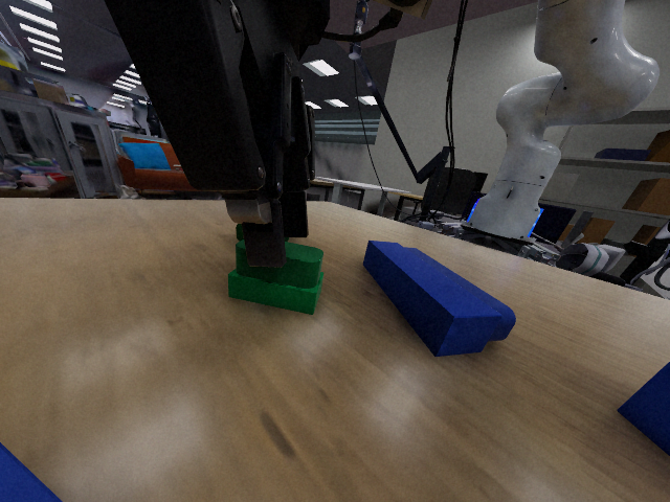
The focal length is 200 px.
### Estimate the physical length of the blue block @ (465, 322) from the picture.
5.0 in

### What's the distance to the blue block @ (465, 322) from the camera position?
4.5 in

